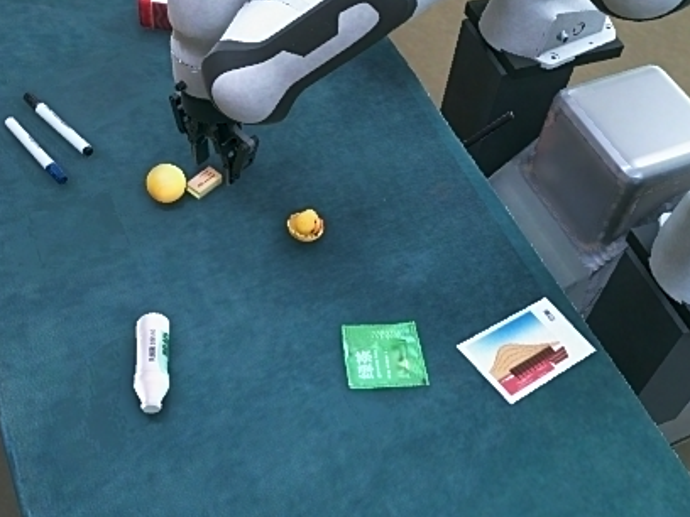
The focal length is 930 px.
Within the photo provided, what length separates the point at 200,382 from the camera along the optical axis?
1080 mm

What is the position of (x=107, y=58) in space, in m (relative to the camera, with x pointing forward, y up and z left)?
(1.384, 0.300, 0.356)

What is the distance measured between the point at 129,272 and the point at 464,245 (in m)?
0.436

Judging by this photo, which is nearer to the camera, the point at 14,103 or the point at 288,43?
the point at 288,43

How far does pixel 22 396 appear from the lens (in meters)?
1.048

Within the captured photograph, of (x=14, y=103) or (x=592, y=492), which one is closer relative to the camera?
(x=592, y=492)

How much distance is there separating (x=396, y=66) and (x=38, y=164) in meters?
0.555

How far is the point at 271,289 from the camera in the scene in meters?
1.166

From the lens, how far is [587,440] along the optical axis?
1.085 meters

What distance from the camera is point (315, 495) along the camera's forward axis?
3.322ft

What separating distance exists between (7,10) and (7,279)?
0.512 meters

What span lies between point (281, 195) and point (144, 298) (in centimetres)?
24.0

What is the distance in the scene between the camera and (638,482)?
1.059 metres

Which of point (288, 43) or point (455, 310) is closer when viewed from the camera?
point (288, 43)

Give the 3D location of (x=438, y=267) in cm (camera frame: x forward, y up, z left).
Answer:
(121.2, -1.2, -12.2)

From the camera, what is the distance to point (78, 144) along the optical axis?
1259 mm

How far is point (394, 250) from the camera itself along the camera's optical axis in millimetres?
1221
